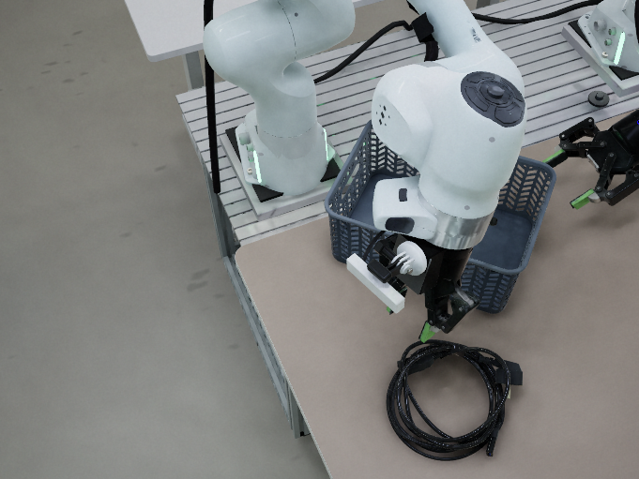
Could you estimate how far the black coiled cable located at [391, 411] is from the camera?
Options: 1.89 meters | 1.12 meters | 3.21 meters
1.12 meters

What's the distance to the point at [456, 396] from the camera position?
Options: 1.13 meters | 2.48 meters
1.13 meters

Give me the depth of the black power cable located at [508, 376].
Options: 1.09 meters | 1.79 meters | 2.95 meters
1.09 meters

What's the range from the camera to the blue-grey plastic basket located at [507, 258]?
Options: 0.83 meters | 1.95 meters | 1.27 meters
1.27 meters

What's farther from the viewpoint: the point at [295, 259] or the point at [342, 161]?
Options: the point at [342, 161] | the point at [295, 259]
the point at [342, 161]

